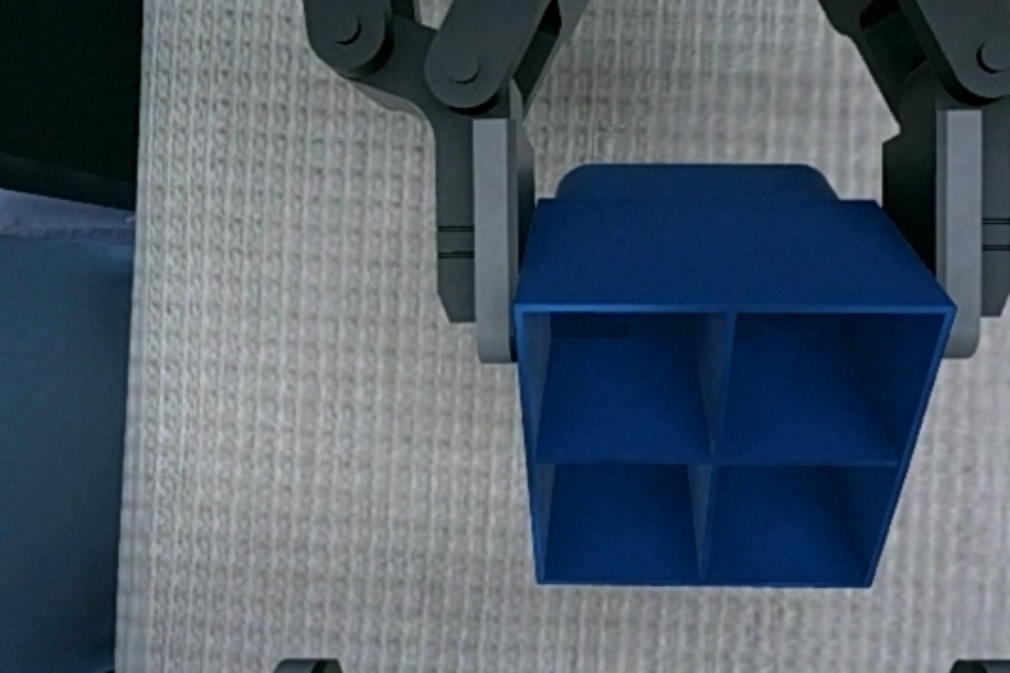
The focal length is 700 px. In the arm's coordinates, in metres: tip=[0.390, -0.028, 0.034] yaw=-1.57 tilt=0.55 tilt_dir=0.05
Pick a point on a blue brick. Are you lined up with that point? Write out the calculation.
Blue brick: pixel (664, 315)
Where the gripper would land: (639, 579)
Offset right in the picture ~ 0.005 m
Offset up in the picture ~ 0.049 m
Picture right, in the arm's axes = (cos(yaw), sin(yaw)) = (cos(-1.57), sin(-1.57)) = (0.001, -1.000)
Picture up, in the arm's axes = (-sin(yaw), cos(yaw)) = (1.000, 0.001)
Move = offset right * picture right + offset up * picture up = 0.005 * (0.001, -1.000) + 0.049 * (1.000, 0.001) = (0.049, -0.005) m
New position = tip + move = (0.390, -0.028) + (0.049, -0.005) = (0.439, -0.033) m
Length of the move = sqrt(0.049**2 + (-0.005)**2) = 0.049 m
Lined up (within 0.02 m)? 0.049 >= 0.02, so no
